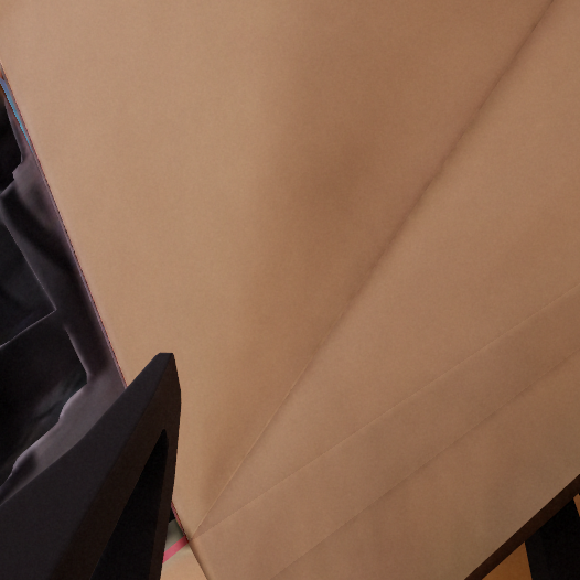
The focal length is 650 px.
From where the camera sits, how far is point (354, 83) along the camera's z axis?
0.584ft

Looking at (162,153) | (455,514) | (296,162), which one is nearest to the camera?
(455,514)

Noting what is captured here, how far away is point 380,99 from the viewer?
6.71 inches

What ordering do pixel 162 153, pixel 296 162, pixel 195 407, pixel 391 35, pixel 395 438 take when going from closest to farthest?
pixel 395 438, pixel 391 35, pixel 296 162, pixel 195 407, pixel 162 153

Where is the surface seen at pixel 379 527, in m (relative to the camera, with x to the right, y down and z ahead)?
(0.018, 0.048, 0.129)

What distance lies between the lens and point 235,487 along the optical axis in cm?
19.7

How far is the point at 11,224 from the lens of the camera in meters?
0.369

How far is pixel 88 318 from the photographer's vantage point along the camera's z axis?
0.309 metres

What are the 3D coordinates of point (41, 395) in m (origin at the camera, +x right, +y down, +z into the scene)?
(-0.131, 0.056, 0.346)

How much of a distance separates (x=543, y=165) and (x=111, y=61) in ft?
0.726

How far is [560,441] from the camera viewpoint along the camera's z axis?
9.4 centimetres

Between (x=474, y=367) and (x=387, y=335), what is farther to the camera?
(x=387, y=335)

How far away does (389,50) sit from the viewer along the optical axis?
17.0 cm

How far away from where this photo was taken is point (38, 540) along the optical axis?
77 mm

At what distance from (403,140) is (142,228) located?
4.98 inches

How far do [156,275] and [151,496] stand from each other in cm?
13.8

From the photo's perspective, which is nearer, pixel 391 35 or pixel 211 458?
pixel 391 35

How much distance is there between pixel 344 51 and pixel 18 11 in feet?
0.918

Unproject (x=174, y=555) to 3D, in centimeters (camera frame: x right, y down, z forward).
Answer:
(-3.9, 8.9, 21.9)

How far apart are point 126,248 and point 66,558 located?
19.9 cm

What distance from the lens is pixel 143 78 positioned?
0.264 metres

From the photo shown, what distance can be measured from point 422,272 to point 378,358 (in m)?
0.022

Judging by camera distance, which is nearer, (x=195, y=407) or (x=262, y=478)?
(x=262, y=478)
